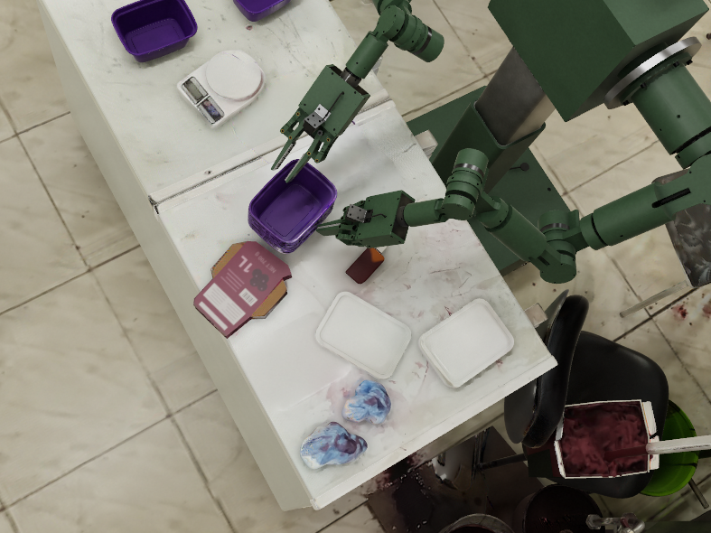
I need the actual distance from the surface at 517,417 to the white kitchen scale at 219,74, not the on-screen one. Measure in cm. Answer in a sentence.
That's roughly 107 centimeters.
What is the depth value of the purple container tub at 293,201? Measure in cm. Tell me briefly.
Roughly 173 centimeters.
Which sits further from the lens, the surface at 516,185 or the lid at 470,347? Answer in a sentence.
The surface at 516,185 is the more distant one.
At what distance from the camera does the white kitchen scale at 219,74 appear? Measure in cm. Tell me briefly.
182 centimeters or so.
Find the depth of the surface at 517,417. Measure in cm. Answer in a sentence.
It's about 203 centimeters away.
